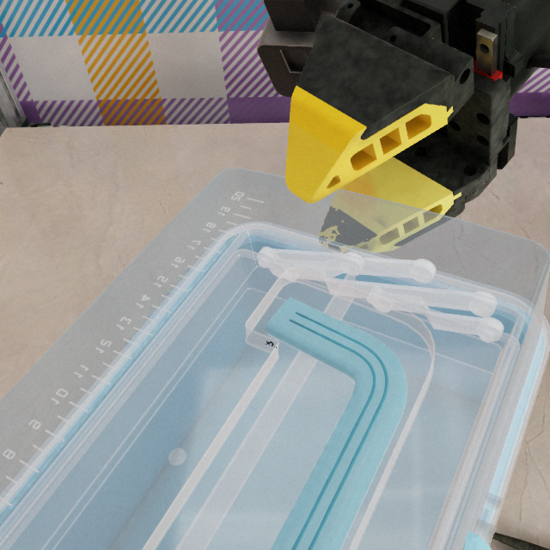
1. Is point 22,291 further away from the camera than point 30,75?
no
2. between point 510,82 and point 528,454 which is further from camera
point 528,454
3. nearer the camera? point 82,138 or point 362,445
point 362,445
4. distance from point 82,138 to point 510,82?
55.7 cm
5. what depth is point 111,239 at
56.6 cm
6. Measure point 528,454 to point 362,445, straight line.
28.3 cm
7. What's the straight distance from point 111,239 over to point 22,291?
9.4 cm
